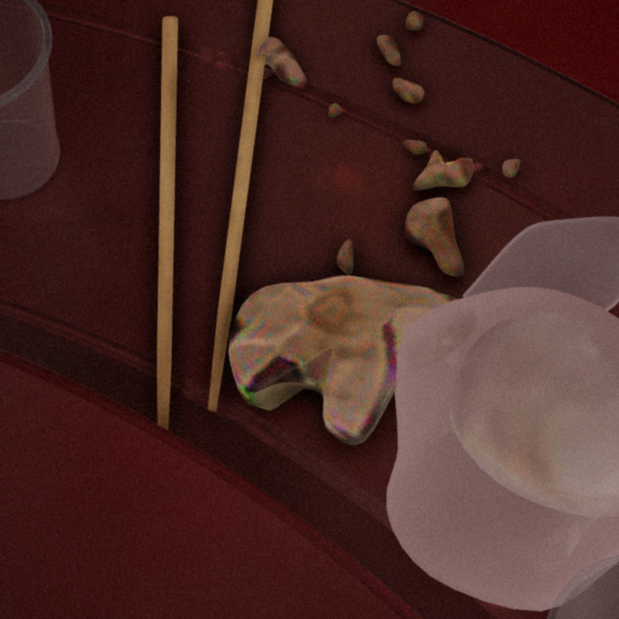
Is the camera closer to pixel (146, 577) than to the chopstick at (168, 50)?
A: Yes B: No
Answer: A: Yes
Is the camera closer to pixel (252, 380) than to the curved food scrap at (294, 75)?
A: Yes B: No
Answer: A: Yes
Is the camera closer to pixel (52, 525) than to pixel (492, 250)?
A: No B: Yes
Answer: B: Yes
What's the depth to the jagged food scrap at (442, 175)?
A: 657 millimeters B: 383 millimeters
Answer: A: 657 millimeters
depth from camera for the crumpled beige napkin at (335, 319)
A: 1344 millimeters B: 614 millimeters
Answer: B: 614 millimeters
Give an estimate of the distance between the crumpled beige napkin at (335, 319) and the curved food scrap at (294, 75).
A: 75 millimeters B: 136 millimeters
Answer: B: 136 millimeters
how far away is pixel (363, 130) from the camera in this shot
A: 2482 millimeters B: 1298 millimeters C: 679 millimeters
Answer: C: 679 millimeters
